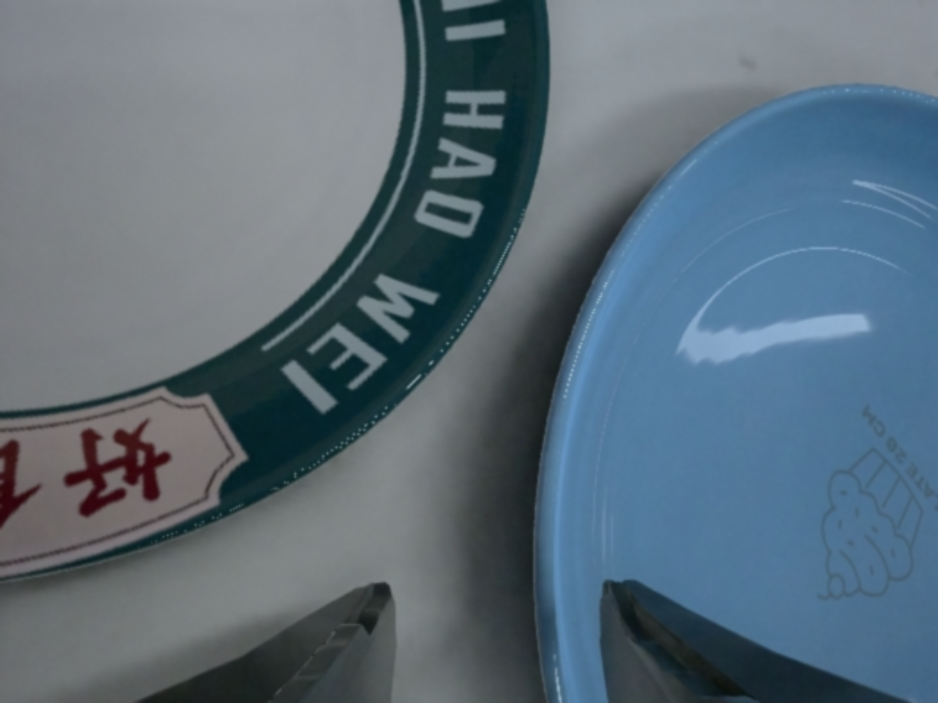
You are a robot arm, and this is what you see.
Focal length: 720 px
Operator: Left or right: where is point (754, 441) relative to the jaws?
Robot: right
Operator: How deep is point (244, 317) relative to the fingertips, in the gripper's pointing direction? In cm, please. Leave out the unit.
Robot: 3.9
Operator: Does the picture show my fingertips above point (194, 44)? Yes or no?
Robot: no
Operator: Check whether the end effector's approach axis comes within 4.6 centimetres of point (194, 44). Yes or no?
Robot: no
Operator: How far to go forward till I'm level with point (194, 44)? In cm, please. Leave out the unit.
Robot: 6.9
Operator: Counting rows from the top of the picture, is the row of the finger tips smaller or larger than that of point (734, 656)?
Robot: smaller
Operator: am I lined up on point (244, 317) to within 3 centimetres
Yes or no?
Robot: no
